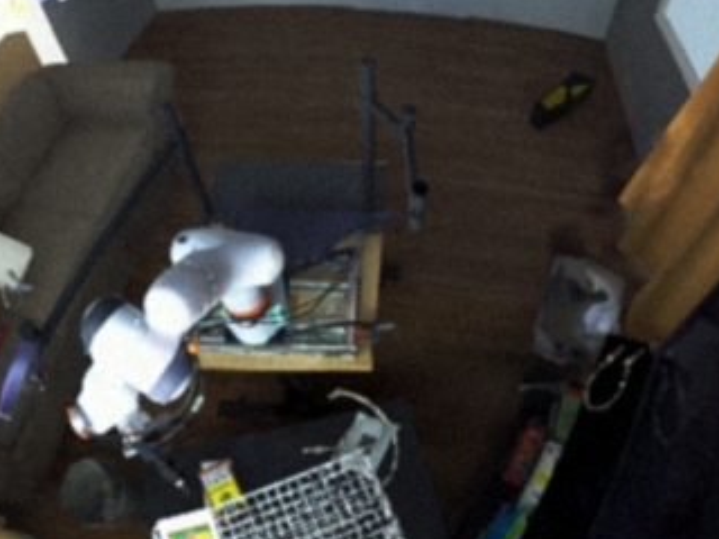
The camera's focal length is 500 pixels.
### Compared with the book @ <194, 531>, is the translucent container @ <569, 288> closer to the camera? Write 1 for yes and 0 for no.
0

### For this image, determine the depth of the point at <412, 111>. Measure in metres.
About 1.04 m

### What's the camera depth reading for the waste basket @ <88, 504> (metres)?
About 1.60 m

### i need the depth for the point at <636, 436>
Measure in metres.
About 1.24 m

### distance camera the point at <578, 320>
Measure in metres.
About 2.18 m

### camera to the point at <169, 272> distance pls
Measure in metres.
About 0.82 m

